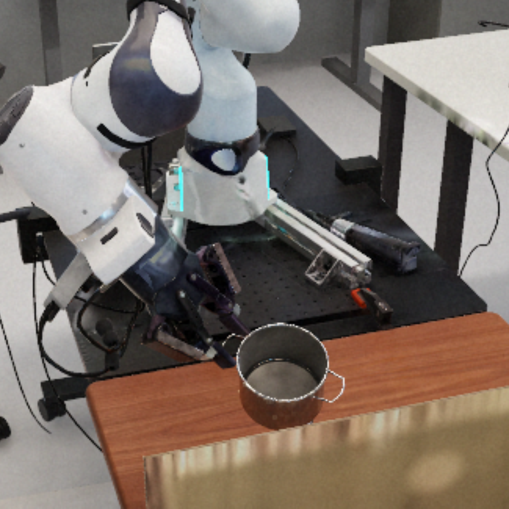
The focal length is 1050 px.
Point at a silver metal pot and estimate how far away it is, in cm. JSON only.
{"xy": [279, 389], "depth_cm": 114.6}
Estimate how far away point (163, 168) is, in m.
2.012
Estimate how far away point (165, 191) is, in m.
1.871
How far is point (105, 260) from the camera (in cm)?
98.6
